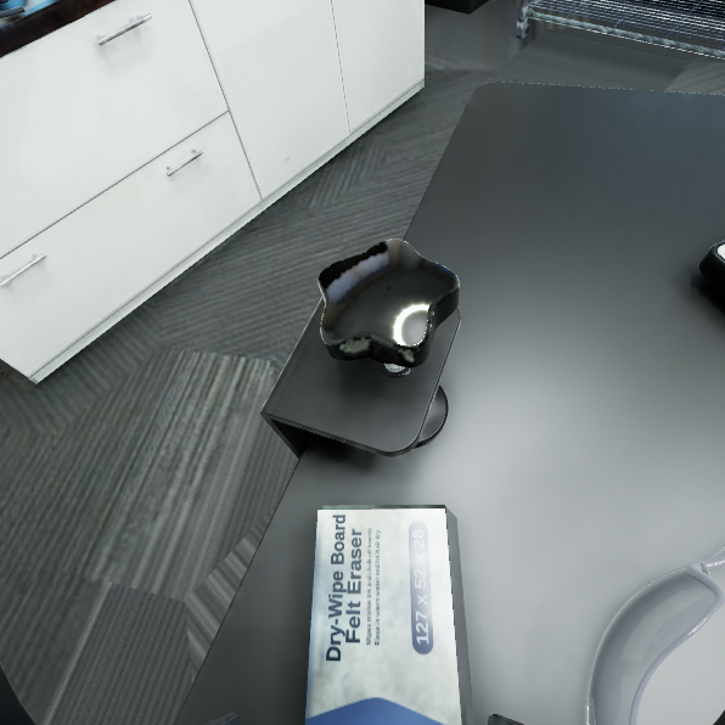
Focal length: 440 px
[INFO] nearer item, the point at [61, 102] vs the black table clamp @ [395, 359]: black table clamp @ [395, 359]
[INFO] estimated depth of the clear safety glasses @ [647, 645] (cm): 13
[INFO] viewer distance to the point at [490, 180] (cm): 30
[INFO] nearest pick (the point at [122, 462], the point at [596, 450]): point at [596, 450]
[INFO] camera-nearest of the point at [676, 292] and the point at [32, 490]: point at [676, 292]
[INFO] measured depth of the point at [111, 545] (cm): 103
